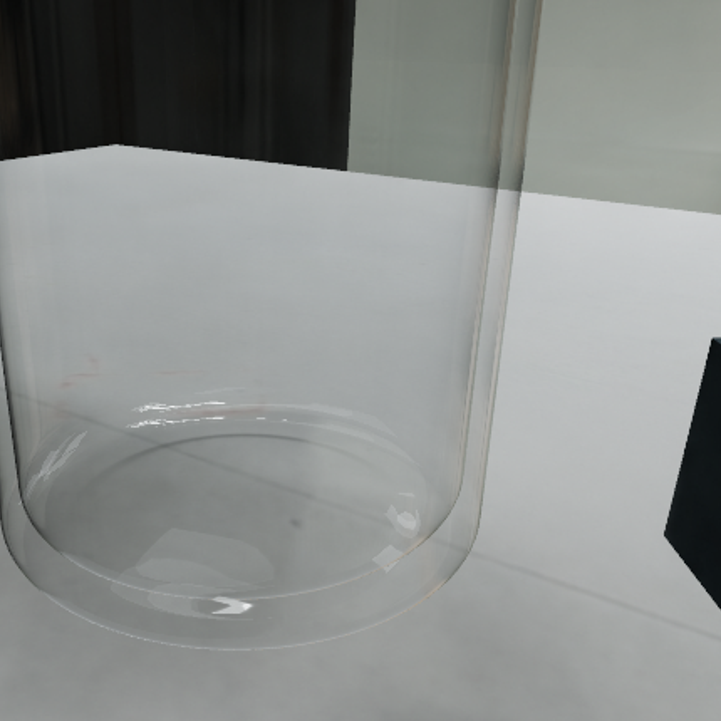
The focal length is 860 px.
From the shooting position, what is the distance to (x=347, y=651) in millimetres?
108

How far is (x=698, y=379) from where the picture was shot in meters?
0.204

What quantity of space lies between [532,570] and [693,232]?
0.261m

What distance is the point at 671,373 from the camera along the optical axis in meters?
0.207

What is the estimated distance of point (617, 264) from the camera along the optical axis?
302mm

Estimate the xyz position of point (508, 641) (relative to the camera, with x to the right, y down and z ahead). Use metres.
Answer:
(0.019, 0.037, 0.112)

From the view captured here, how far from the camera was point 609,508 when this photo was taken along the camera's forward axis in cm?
14.6

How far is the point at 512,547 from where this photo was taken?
0.133m

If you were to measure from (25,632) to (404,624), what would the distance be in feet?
0.164

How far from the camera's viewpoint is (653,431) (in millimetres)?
176

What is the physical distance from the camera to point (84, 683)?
99 millimetres

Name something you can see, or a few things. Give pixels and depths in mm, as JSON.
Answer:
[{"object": "clear glass jar", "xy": [215, 227], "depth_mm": 84}]

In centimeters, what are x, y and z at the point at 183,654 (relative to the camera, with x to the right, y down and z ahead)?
(-2.2, 3.7, 10.5)
